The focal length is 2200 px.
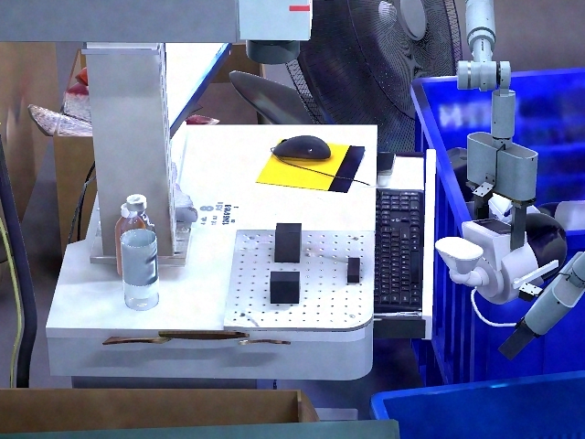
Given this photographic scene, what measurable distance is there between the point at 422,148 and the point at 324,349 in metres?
1.058

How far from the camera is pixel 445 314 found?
185.83 inches

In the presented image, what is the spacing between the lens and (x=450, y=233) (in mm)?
4621

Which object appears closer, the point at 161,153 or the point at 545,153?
the point at 161,153

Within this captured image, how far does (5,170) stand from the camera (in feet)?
12.857

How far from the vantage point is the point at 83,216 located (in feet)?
17.781

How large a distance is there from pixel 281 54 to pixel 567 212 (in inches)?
56.54

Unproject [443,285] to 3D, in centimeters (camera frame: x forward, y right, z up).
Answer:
(483.8, 33.2, -14.6)

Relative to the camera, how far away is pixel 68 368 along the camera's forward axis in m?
3.969

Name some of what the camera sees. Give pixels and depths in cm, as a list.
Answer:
- keyboard tray [399, 322]: 400.8 cm
- black cable [32, 331]: 398.4 cm
- clear water bottle [143, 284]: 393.4 cm

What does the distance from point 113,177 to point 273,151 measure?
527mm

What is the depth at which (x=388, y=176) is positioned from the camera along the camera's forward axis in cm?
454.6

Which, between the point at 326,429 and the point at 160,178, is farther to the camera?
the point at 160,178

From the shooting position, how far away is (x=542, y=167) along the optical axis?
16.692ft

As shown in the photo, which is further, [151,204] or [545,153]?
[545,153]

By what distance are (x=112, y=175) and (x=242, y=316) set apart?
14.25 inches

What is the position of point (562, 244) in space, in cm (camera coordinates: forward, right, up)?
(409.2, 50.2, -4.7)

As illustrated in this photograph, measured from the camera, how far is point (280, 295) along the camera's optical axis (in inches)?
155.87
